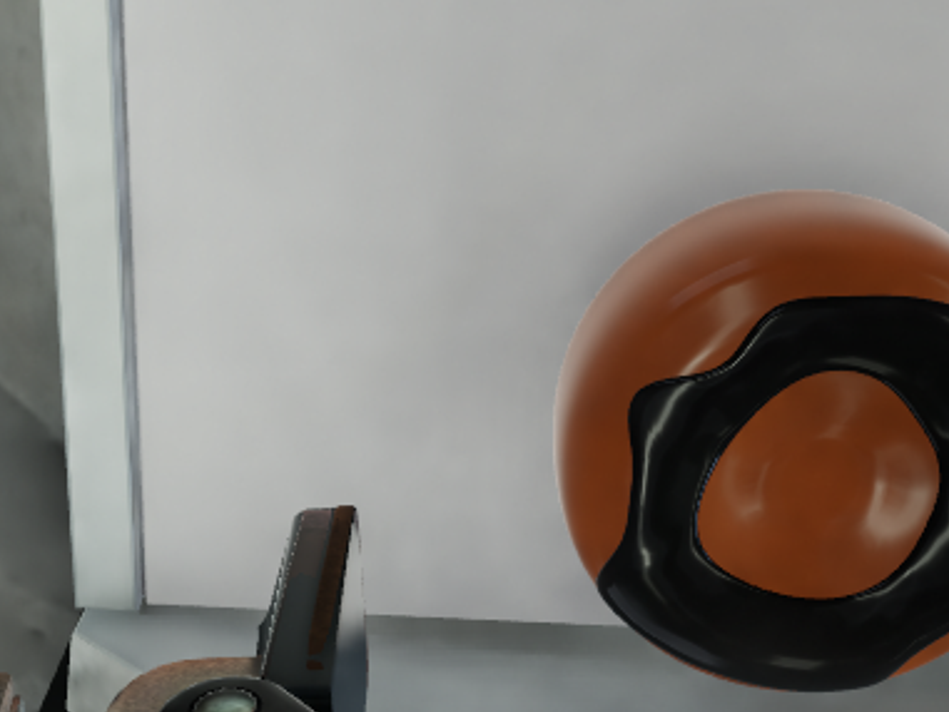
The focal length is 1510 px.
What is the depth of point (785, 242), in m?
0.165
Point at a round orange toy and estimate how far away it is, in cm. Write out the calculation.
Pixel: (853, 519)
Opposite edges: (813, 189), (813, 691)
Size in the image = 691 - 189 = 502 px
True size ≈ 5.9 cm
Distance from the camera = focal length × true size / size in the image = 1510 × 5.9 / 502 = 17.7 cm
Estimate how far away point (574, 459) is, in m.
0.174
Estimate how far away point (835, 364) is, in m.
0.164
